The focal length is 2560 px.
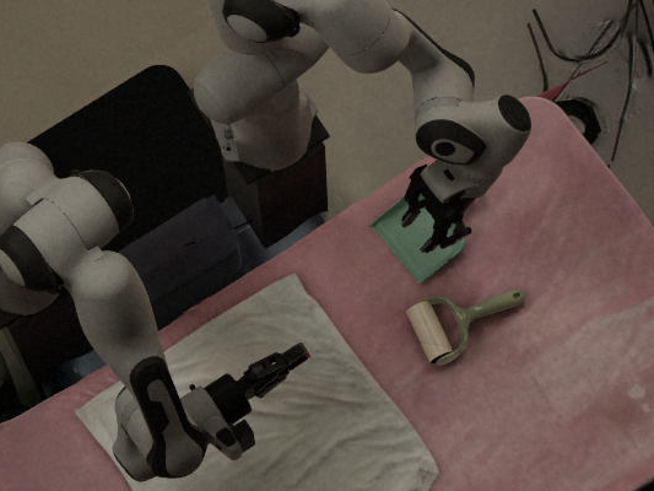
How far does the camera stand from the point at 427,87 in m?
4.075

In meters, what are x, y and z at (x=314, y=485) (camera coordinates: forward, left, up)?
(4.317, 0.021, -0.405)

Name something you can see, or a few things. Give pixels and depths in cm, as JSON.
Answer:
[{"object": "cream cylindrical roll", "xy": [417, 318], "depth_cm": 436.2}, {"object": "lint roller", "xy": [464, 314], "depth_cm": 436.2}]

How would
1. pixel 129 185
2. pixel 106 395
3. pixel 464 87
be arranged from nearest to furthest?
pixel 464 87, pixel 106 395, pixel 129 185

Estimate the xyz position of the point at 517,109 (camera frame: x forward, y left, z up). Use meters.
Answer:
(4.057, -0.302, 0.215)

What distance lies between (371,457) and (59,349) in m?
0.673

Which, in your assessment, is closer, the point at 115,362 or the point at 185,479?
the point at 115,362

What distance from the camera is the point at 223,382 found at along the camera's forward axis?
4130 mm

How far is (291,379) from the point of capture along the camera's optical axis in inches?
172.04

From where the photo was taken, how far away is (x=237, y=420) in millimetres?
4143

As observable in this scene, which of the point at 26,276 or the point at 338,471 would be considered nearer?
the point at 26,276

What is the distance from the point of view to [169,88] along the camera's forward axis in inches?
202.36

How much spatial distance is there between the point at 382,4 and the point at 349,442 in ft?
2.761

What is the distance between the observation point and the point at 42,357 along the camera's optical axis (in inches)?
182.92

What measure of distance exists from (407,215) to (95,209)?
68.4 cm

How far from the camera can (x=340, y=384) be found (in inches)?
172.01

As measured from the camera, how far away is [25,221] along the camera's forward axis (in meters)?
3.777

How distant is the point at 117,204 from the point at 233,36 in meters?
0.380
